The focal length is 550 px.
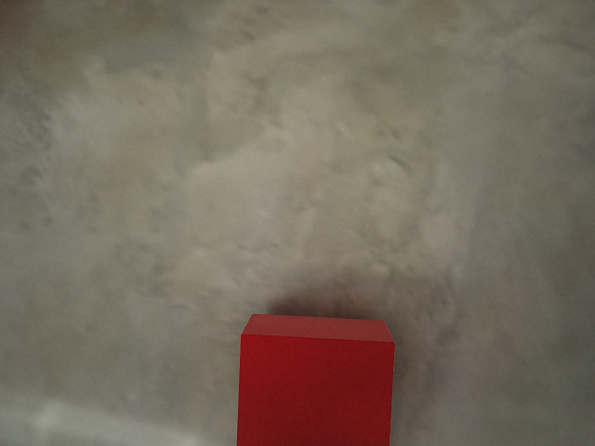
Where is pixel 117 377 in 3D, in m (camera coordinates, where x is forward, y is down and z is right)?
(0.141, 0.040, -0.046)

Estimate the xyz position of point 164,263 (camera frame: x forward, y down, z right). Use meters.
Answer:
(0.139, 0.010, -0.033)

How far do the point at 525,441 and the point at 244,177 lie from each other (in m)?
0.096

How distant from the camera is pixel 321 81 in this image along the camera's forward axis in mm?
135

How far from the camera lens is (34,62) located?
13.8cm

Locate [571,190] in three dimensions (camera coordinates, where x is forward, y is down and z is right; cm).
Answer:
(13.4, -0.8, 6.6)

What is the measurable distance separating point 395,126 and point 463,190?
0.023 metres

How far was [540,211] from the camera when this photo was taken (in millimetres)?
134

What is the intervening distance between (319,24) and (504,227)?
6.7 cm

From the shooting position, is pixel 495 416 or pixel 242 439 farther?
pixel 495 416

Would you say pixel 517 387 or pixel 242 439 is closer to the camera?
pixel 242 439

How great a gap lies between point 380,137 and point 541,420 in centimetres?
8.0

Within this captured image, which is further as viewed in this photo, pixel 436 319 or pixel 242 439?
pixel 436 319

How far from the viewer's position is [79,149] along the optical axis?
0.454 ft

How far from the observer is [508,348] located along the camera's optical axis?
137 millimetres

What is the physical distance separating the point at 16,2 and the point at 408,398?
0.138 meters

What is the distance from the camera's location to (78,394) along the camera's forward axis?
5.60 inches

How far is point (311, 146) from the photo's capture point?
5.35 inches

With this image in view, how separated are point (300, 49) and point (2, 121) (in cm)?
7.7

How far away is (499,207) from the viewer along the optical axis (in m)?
0.135

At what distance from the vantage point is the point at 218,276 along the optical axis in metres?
0.139
